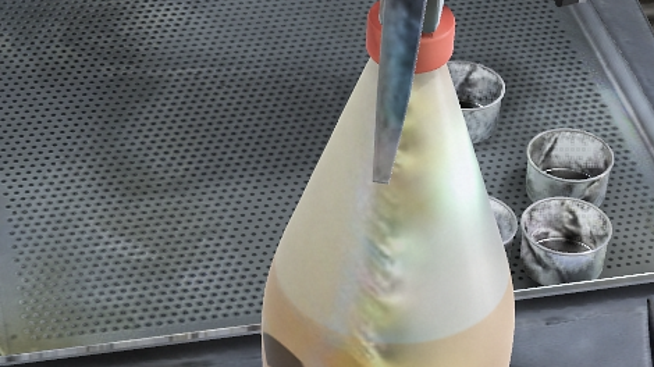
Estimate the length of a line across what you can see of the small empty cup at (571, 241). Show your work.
Physical size ≈ 4.0 cm
Opposite edges: (522, 241), (608, 241)
Size in pixels = 608 − 522 = 86 px
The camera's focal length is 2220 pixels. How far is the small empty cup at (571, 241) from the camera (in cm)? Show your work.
Distance from the camera = focal length × physical size / size in pixels = 2220 × 4.0 / 86 = 103.3 cm
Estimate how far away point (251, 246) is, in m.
1.042
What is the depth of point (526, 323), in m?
1.017
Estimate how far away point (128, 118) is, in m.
1.114
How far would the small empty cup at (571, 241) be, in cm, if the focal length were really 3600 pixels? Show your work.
Distance from the camera = focal length × physical size / size in pixels = 3600 × 4.0 / 86 = 167.4 cm
